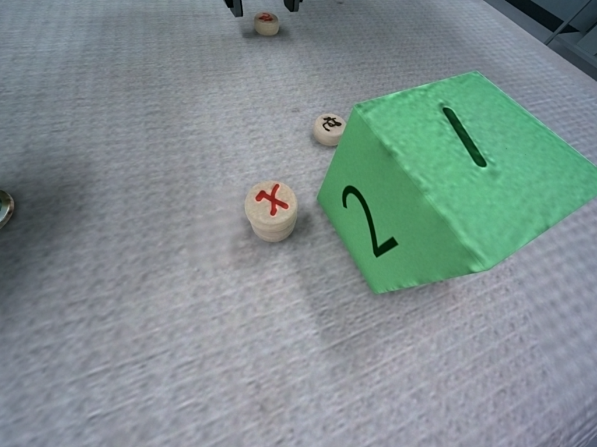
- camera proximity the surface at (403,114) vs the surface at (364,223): surface at (403,114)
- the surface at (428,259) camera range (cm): 7
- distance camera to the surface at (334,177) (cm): 10
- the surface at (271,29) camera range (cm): 20
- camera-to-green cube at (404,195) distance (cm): 7
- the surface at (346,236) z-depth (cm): 12
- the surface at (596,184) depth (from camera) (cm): 7
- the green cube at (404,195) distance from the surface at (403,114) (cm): 3
